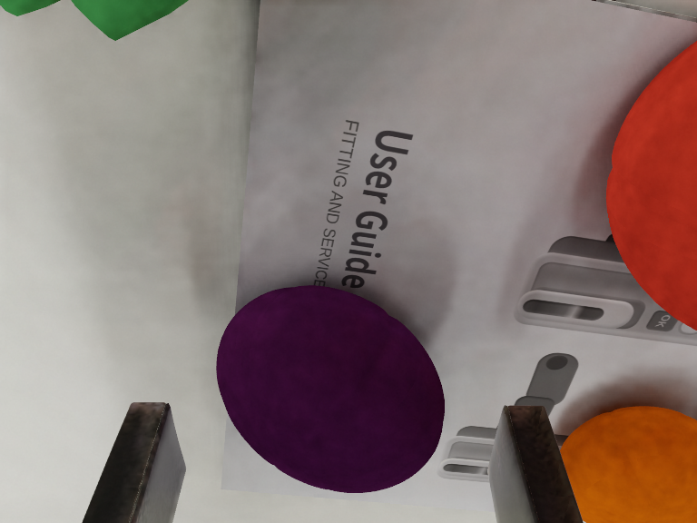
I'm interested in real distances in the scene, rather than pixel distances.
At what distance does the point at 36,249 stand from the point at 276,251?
5.1cm

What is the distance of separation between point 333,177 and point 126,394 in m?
0.09

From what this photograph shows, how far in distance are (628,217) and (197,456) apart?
0.443ft

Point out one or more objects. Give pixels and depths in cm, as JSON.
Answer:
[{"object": "plush plum", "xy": [312, 385], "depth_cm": 9.6}]

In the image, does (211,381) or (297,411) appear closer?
(297,411)

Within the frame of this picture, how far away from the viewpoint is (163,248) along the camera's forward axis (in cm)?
12.0

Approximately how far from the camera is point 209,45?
9.4cm

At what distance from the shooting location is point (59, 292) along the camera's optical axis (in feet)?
0.42

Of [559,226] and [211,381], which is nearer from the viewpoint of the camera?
[559,226]

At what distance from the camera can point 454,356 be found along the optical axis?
0.449 ft

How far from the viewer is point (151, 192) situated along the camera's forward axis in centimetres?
11.2

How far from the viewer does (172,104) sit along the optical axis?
0.330 feet

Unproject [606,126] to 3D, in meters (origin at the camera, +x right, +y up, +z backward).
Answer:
(0.044, 0.023, -0.096)

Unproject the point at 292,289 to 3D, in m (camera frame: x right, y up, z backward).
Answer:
(-0.011, -0.005, -0.109)

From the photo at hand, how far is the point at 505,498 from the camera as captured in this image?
9.9cm

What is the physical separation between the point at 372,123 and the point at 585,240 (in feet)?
0.17

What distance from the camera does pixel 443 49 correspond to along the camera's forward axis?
88 millimetres

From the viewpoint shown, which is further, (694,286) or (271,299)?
(271,299)
